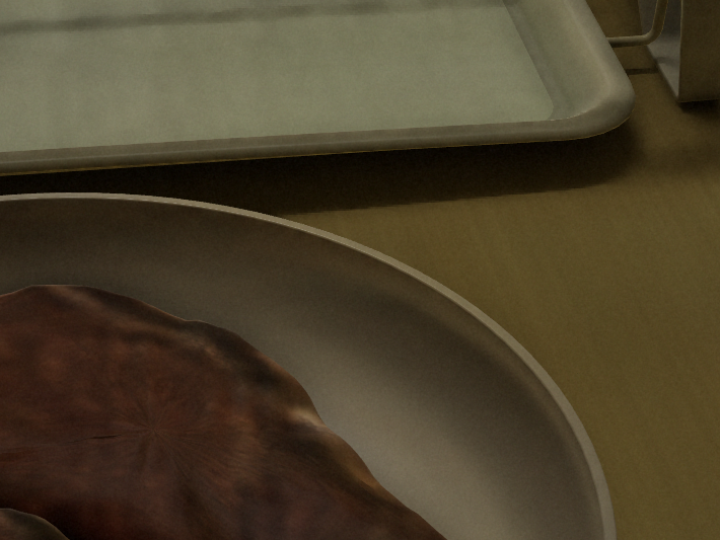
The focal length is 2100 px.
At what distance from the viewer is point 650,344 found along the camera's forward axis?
1.563ft

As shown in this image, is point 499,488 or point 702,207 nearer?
point 499,488

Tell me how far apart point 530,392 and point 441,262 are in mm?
95

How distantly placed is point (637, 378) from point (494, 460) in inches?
2.49

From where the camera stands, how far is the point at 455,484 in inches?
16.47

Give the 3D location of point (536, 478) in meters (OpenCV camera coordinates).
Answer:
(0.034, 0.040, 0.404)

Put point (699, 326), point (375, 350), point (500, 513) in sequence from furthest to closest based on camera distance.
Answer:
1. point (699, 326)
2. point (375, 350)
3. point (500, 513)

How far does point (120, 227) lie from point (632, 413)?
0.390 feet

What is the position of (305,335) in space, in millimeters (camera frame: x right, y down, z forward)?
(-12, 14, 451)

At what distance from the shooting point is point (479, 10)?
597 mm

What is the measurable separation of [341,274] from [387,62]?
136 mm

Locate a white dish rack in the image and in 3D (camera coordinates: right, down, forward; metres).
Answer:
[698,74], at (0.090, -0.052, 0.557)

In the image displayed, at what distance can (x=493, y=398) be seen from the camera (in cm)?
42.1

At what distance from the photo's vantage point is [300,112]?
0.55 metres

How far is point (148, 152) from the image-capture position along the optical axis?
50.9cm

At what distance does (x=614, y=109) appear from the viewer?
534 mm

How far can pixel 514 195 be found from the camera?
1.730 feet

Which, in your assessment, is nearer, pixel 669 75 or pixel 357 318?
pixel 357 318
